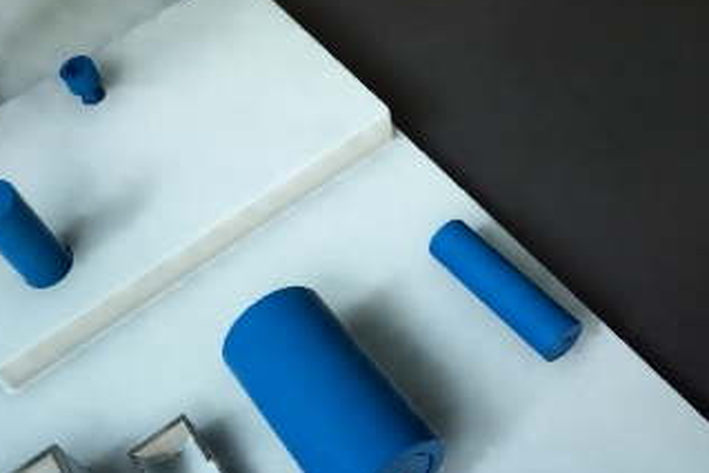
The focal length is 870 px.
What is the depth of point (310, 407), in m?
0.214
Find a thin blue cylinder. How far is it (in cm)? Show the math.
Position in the image: (503, 292)
Edges: (440, 228), (569, 348)
Apparent size = sqrt((569 - 440)**2 + (348 - 228)**2) = 176 px
True size ~ 5.1 cm
Distance from the camera = focal length * true size / apparent size = 870 * 5.1 / 176 = 25.2 cm
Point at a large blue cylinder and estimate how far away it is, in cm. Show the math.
Position in the image: (281, 345)
Edges: (283, 443), (377, 363)
Apparent size = sqrt((377 - 283)**2 + (443 - 363)**2) = 123 px
True size ~ 3.1 cm
Distance from the camera = focal length * true size / apparent size = 870 * 3.1 / 123 = 21.9 cm
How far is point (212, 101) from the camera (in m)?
0.303
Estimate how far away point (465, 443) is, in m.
0.234
